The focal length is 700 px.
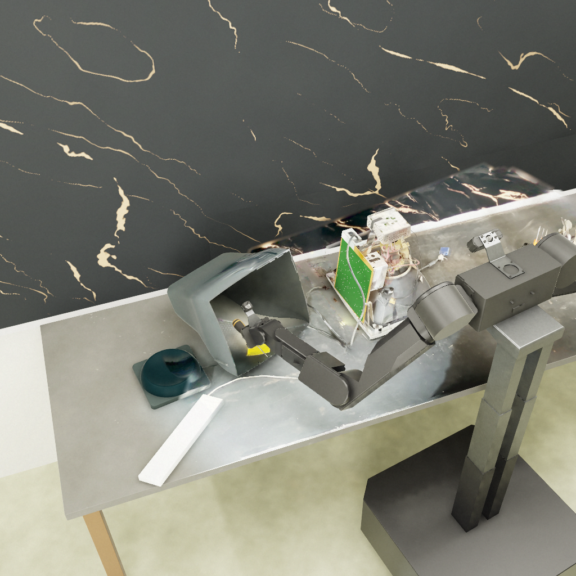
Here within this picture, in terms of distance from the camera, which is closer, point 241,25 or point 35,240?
point 241,25

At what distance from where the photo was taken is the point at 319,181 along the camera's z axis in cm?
246.6

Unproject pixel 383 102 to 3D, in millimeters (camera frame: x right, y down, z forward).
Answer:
(319, -623, 2346)

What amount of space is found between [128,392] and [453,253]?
1.320 metres

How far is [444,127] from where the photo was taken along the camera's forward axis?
2.506 meters

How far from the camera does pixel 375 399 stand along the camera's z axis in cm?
217.3

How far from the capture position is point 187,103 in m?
2.109

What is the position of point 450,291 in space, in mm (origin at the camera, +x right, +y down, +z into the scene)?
(407, 8, 1749)

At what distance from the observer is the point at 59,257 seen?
2.301 meters

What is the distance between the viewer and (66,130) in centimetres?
203.4

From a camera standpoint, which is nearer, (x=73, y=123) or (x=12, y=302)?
(x=73, y=123)

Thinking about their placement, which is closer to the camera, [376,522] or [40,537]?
[376,522]

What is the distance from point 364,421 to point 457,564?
0.629m

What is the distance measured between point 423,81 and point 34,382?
5.796 feet

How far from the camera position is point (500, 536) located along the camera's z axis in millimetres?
2369

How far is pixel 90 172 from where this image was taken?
84.43 inches

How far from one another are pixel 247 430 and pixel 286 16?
122.6cm

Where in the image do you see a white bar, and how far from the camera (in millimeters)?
(204,406), 2137 millimeters
